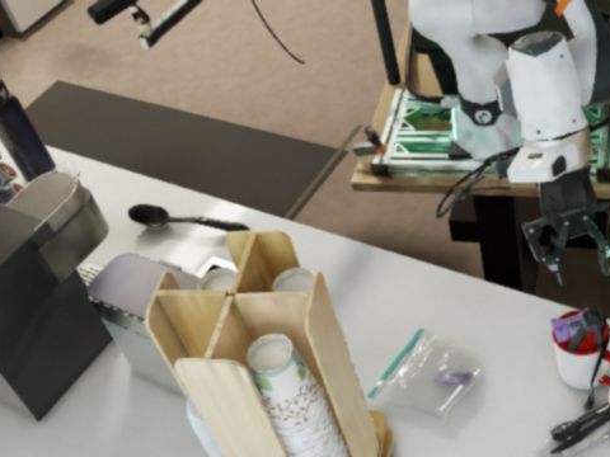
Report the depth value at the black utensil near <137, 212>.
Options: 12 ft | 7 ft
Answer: 7 ft
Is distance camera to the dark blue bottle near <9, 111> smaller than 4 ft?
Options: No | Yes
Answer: No
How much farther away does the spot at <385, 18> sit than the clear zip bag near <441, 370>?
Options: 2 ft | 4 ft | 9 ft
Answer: 2 ft
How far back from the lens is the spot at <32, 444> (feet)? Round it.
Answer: 5 ft.
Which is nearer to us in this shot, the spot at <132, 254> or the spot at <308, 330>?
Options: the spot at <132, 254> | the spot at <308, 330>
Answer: the spot at <308, 330>
